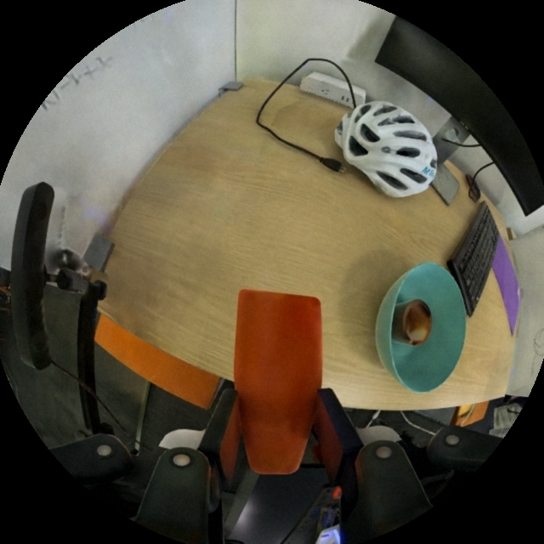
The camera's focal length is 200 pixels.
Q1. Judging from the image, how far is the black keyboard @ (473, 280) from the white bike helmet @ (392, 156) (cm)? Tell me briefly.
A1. About 31.0cm, straight-line.

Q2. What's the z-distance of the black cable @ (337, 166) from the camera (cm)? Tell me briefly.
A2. 29.6cm, roughly.

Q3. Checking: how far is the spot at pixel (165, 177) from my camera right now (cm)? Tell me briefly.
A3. Close to 28.0cm.

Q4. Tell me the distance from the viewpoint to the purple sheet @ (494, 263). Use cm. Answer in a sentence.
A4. Its depth is about 30.8cm.

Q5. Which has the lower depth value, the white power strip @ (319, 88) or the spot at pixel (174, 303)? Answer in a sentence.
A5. It looks like the spot at pixel (174, 303) is nearer.

